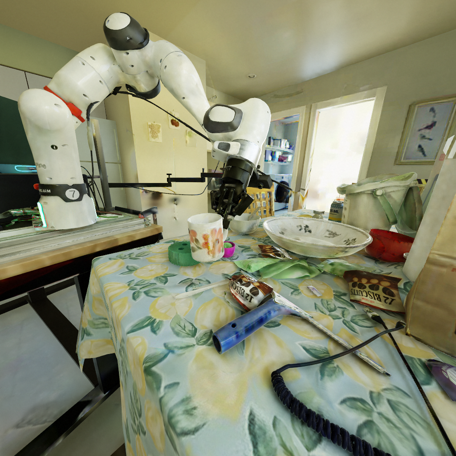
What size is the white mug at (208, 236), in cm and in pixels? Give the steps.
Actual size ≈ 12.6 cm
Edge pixels: (205, 213), (212, 261)
Size in the image = √((212 − 205)² + (261 − 213)²) = 49 px
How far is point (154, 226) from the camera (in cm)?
83.3
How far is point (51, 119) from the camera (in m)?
0.475
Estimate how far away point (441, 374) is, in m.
0.228
